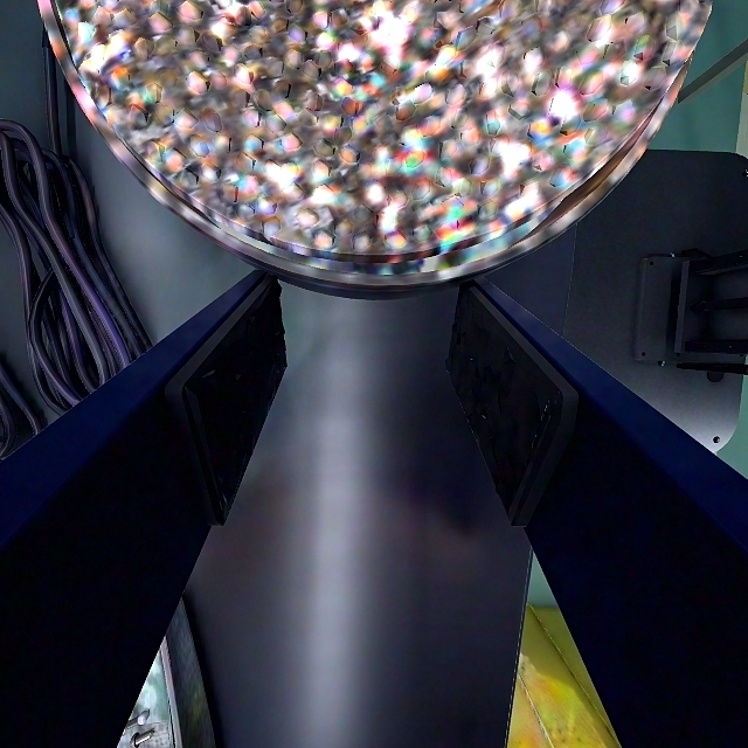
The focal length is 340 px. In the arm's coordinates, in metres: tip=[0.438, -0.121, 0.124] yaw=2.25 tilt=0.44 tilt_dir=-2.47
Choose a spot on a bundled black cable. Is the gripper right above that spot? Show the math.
Bundled black cable: pixel (57, 231)
Where the gripper would land: (364, 332)
Offset right in the image ~ -0.118 m
Offset up in the image ~ 0.036 m
Image right, in the arm's axes = (cos(yaw), sin(yaw)) = (cos(2.25), sin(2.25)) = (-0.628, 0.778)
Image up, in the arm's axes = (-sin(yaw), cos(yaw)) = (-0.778, -0.628)
Move = offset right * image right + offset up * image up = -0.118 * (-0.628, 0.778) + 0.036 * (-0.778, -0.628) = (0.046, -0.114) m
Target = tip + move = (0.438, -0.121) + (0.046, -0.114) = (0.484, -0.235) m
Length of the move = sqrt(0.046**2 + (-0.114)**2) = 0.123 m
Lined up (within 0.02 m)? 0.123 >= 0.02, so no
